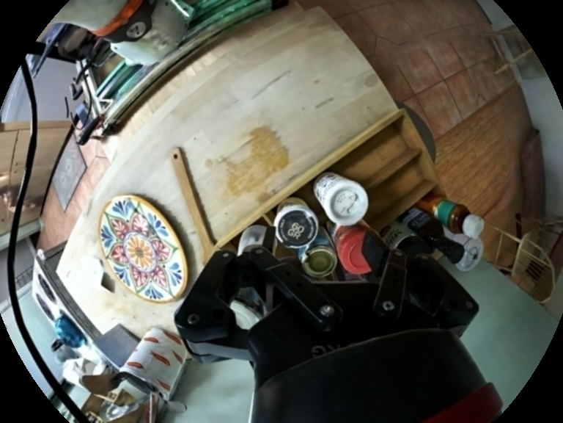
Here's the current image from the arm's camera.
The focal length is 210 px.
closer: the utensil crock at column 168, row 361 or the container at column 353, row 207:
The container
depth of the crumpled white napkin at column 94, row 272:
402 millimetres
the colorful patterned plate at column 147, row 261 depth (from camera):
380 millimetres
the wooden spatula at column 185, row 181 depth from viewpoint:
328 millimetres
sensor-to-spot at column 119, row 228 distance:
361 millimetres
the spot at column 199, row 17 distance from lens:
279 millimetres
